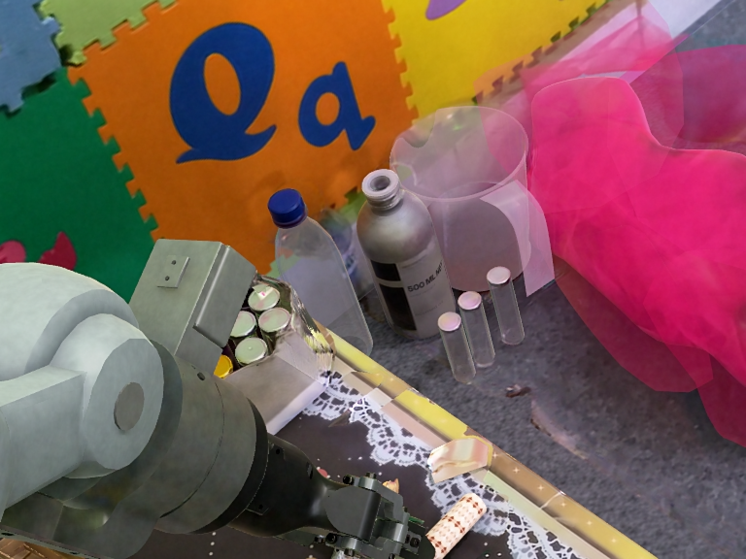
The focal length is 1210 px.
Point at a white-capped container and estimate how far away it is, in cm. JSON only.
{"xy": [269, 302], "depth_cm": 81.9}
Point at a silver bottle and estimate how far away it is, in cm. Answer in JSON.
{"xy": [389, 213], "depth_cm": 111.5}
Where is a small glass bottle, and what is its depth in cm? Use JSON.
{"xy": [493, 278], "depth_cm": 113.0}
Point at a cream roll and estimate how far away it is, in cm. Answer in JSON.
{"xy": [453, 521], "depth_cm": 74.3}
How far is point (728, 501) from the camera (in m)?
1.024
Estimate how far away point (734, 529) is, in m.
1.005
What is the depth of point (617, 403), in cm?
111.7
